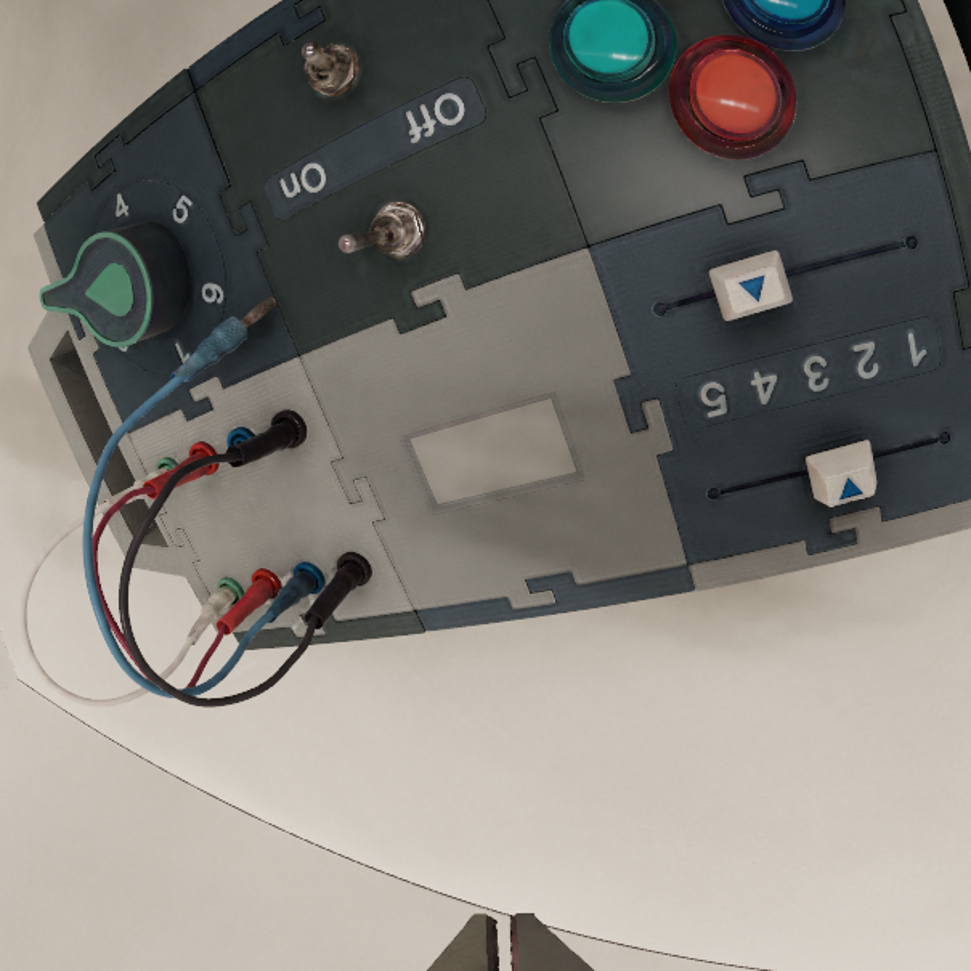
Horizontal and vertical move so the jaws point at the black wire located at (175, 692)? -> Left 88 mm, up 2 mm
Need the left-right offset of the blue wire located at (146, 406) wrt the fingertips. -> Left 102 mm
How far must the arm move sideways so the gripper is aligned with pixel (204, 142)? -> Left 94 mm
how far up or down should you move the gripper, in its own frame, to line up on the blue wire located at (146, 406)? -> Up 80 mm
